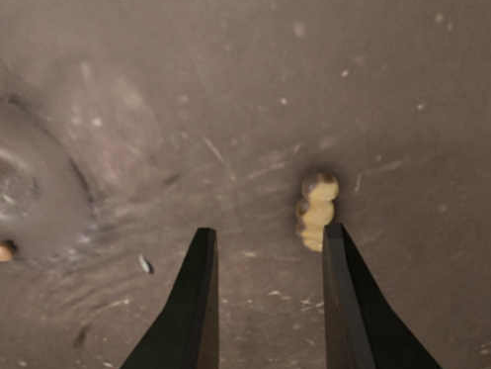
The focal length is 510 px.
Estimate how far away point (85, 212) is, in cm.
20.6
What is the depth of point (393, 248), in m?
0.21
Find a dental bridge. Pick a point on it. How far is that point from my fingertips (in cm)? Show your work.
Where the fingertips would meet: pixel (272, 265), depth ≈ 13.3 cm
Dental bridge: pixel (309, 224), depth ≈ 19.6 cm
Ahead = object depth - fingertip depth = 19.6 - 13.3 = 6.3 cm
Right of the fingertips ≈ 1.7 cm
Down from the fingertips ≈ 0.2 cm
Total distance = √(ahead² + right² + down²) = √(6.3² + 1.7² + 0.2²) = 6.5 cm
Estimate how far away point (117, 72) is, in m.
0.18
